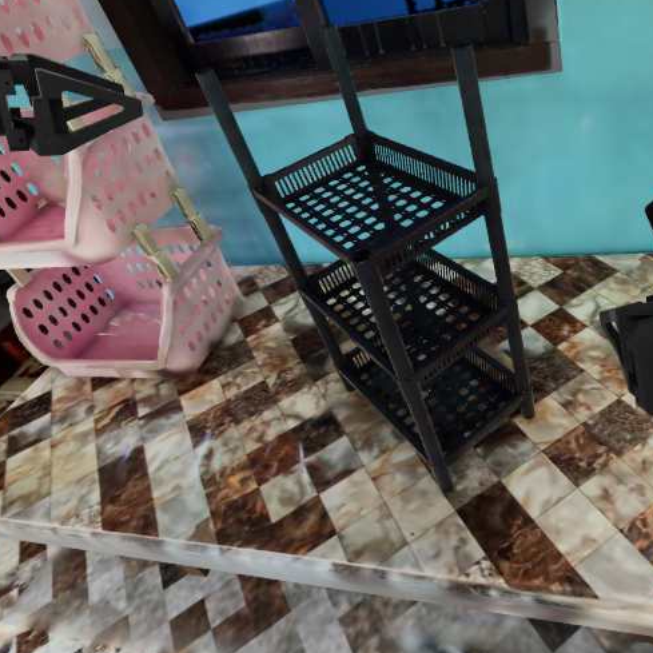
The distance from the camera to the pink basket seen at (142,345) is 116 centimeters.
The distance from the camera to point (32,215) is 111 centimeters.
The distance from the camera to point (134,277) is 125 centimeters.
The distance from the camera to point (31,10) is 75 centimeters.
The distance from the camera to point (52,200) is 114 centimeters.
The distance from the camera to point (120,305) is 129 centimeters.
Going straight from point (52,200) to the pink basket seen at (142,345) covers 31 centimeters.
